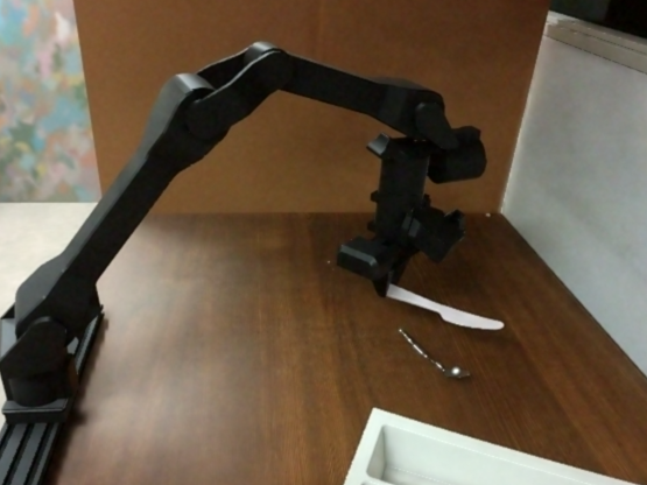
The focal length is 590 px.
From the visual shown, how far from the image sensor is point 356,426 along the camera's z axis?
689 millimetres

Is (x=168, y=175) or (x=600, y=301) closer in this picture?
(x=168, y=175)

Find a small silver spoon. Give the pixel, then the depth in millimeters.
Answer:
[405,332], 849 millimeters

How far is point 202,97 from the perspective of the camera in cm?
55.3

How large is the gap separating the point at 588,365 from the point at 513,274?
0.796ft

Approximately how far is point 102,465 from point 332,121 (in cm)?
72.3

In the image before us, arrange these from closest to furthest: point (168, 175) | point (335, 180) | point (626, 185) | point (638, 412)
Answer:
point (168, 175)
point (638, 412)
point (626, 185)
point (335, 180)

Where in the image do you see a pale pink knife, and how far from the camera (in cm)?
[408, 295], 78.6 cm

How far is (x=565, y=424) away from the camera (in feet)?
2.327

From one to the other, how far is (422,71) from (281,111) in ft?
0.878

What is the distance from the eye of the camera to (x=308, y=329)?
0.851 metres

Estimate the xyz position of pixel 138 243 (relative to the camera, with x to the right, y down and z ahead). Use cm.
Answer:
(-32.9, 0.1, 105.0)

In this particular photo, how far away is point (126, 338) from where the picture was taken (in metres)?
0.809

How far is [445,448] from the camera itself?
611 mm

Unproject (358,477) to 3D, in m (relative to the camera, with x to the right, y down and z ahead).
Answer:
(0.033, 0.224, 0.561)

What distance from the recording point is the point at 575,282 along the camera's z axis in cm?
97.2

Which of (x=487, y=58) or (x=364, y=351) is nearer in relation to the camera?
(x=364, y=351)

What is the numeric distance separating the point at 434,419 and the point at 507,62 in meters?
0.695

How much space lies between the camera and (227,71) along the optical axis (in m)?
0.611
